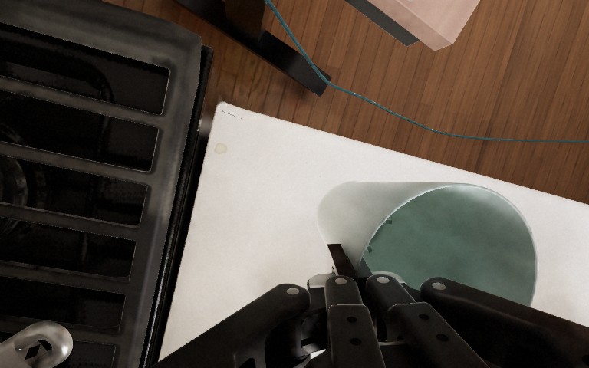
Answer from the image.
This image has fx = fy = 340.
Q1. At what distance from the camera does the grate at (x=184, y=79) appear?
1) 18.2 cm 2) 44.6 cm 3) 28.5 cm
A1. 3

Q2. What's the depth to the surface at (x=469, y=287)?
1) 20.8 cm 2) 11.7 cm
A2. 2

Q3. Tell me how far into the scene the surface at (x=278, y=331) sits, measured from the camera.
1) 11.8 cm 2) 5.9 cm 3) 48.1 cm 4) 23.8 cm
A3. 1

